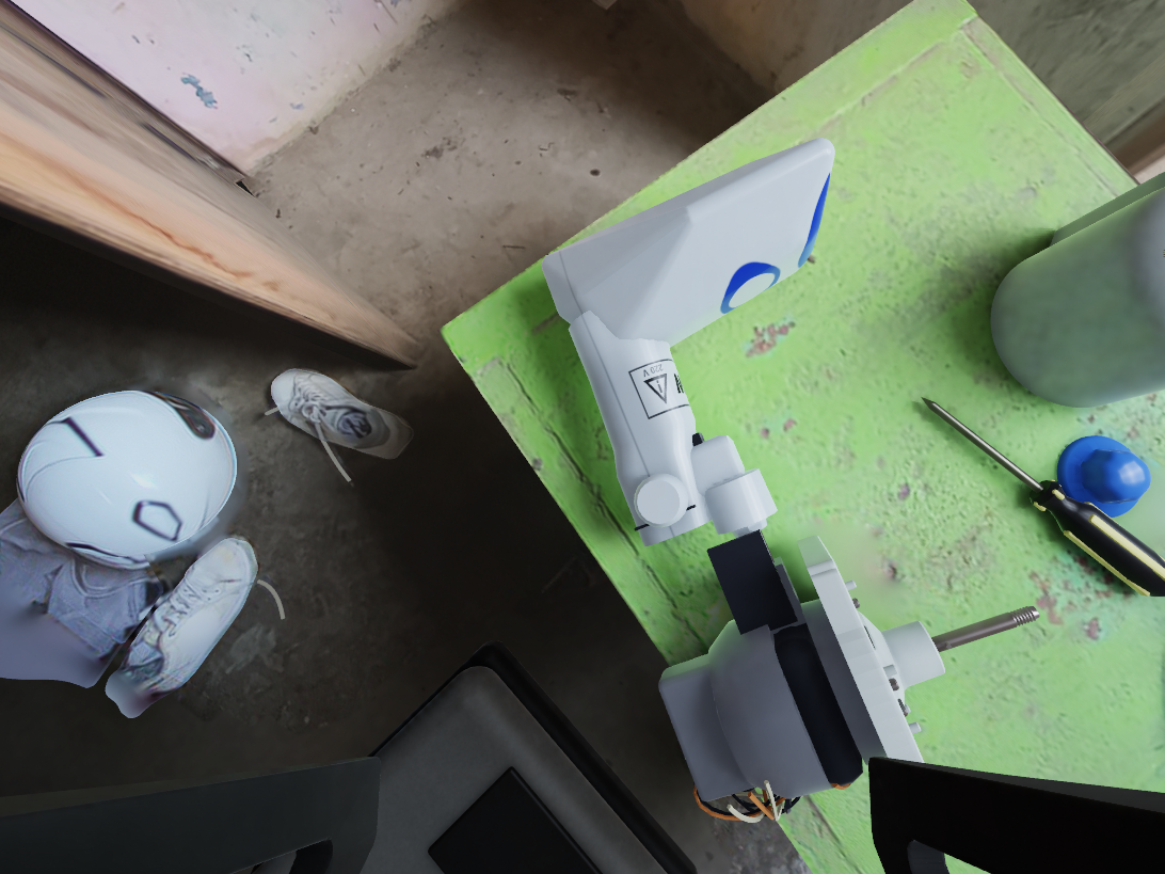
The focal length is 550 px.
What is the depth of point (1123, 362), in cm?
31.0
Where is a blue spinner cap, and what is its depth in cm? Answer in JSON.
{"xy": [1105, 464], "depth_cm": 35.3}
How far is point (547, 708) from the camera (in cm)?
84.7
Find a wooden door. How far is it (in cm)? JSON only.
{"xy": [192, 219], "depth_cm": 63.3}
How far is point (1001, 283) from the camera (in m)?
0.40
